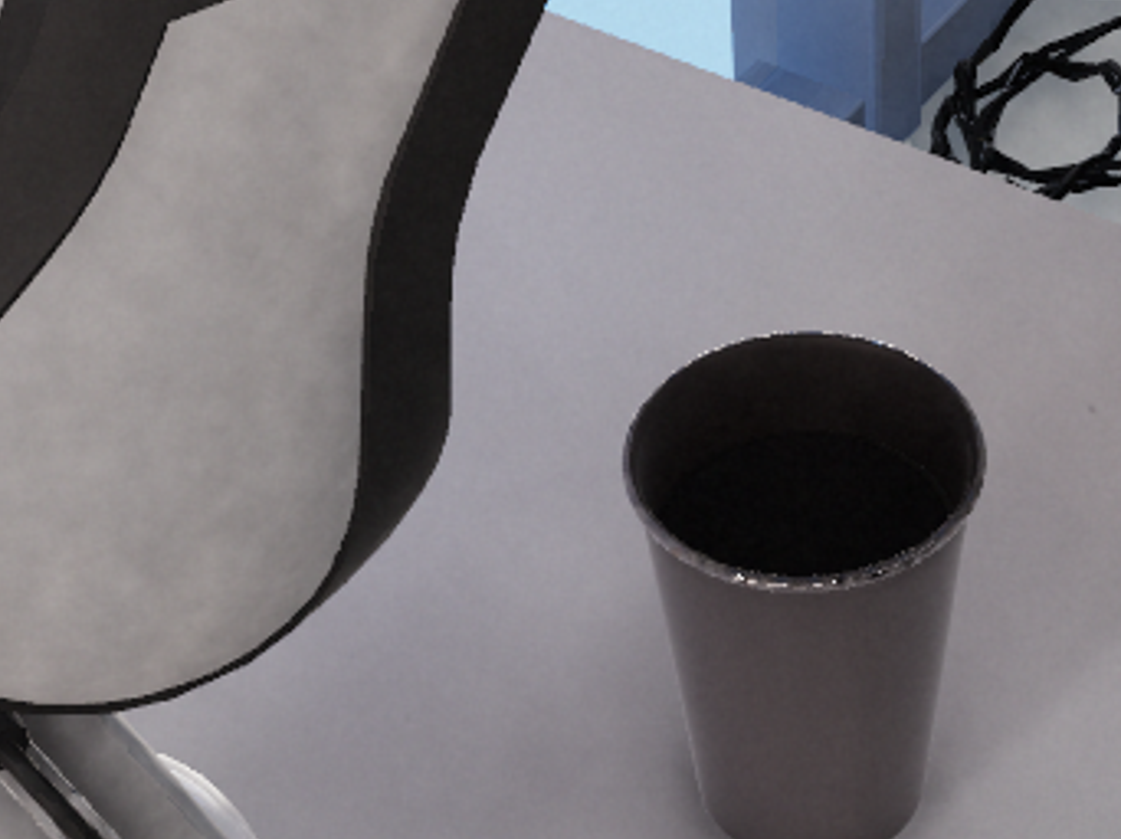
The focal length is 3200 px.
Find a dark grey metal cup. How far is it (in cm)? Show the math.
Pixel: (748, 512)
Edges: (772, 334), (896, 835)
Size in the image = √((896 - 772)² + (835 - 334)²) = 516 px
True size ≈ 13.9 cm
Distance from the camera = focal length × true size / size in the image = 3200 × 13.9 / 516 = 86.2 cm
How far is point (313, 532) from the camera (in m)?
0.42
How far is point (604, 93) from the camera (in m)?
1.09
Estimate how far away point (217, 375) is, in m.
0.39
